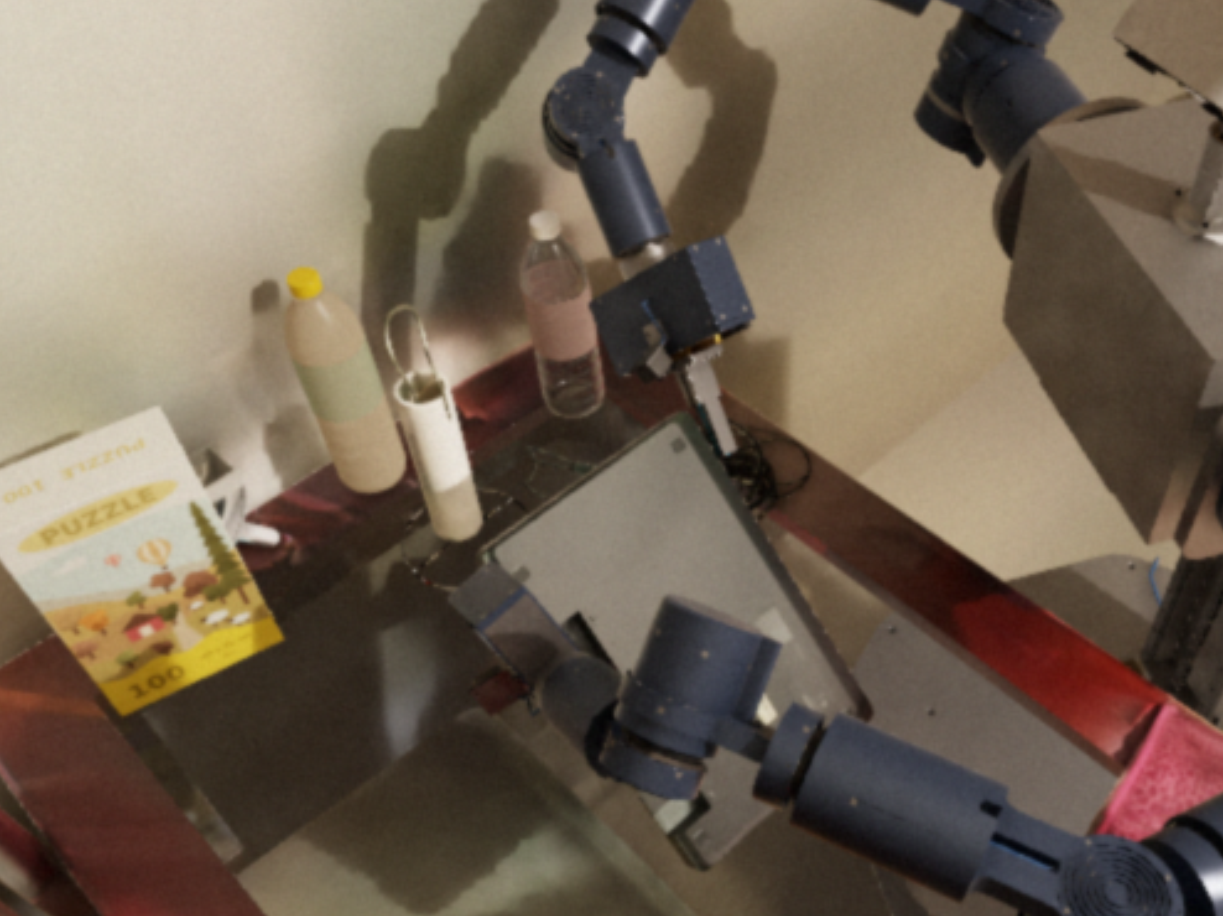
the puzzle box at x=142, y=568 width estimate = 16.4 cm.
